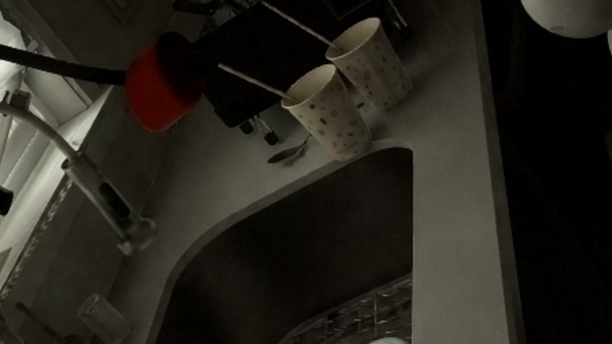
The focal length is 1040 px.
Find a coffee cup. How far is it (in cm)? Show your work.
Position in the image: (343, 125)
Edge pixels: (301, 78), (367, 144)
Size in the image = sqrt((367 - 301)^2 + (144 - 78)^2) = 93 px
Actual size: about 12.9 cm
Depth = focal length * actual size / size in the image = 1040 * 12.9 / 93 = 144.3 cm
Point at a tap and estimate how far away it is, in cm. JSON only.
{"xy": [121, 211], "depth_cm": 112.3}
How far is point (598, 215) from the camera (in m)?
1.721
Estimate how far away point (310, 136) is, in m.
1.517
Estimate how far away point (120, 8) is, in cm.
206.7
